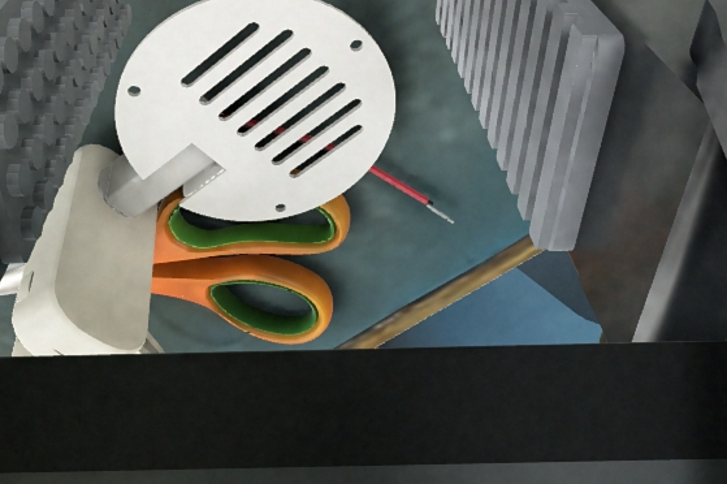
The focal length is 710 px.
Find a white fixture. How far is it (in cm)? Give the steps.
Pixel: (185, 146)
Endpoints: (11, 319), (352, 19)
Size in pixels = sqrt((352 - 11)^2 + (319 - 19)^2) = 454 px
Real size: about 13.0 cm
Distance from the camera = focal length * real size / size in pixels = 710 * 13.0 / 454 = 20.3 cm
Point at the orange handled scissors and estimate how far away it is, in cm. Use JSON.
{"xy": [172, 267], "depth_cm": 28.6}
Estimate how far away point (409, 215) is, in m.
0.25
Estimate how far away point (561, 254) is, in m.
1.01
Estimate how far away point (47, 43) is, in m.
0.07
